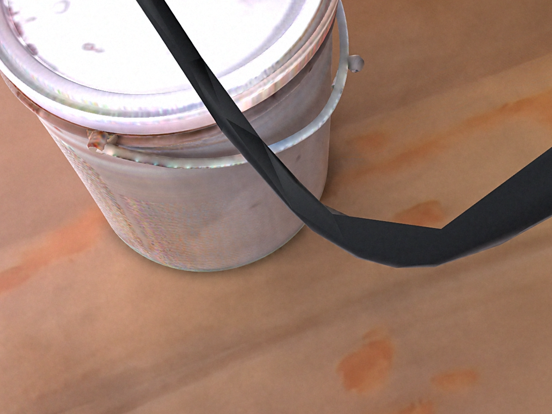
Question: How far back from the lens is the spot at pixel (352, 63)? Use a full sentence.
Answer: Judging by eye, the spot at pixel (352, 63) is 38.4 cm from the camera.

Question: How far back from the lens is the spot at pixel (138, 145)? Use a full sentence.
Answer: Judging by eye, the spot at pixel (138, 145) is 33.1 cm from the camera.

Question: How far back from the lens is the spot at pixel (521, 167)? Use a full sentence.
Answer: Judging by eye, the spot at pixel (521, 167) is 51.3 cm from the camera.

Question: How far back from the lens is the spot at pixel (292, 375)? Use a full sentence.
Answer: Judging by eye, the spot at pixel (292, 375) is 45.9 cm from the camera.

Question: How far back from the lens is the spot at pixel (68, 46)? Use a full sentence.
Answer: Judging by eye, the spot at pixel (68, 46) is 33.2 cm from the camera.

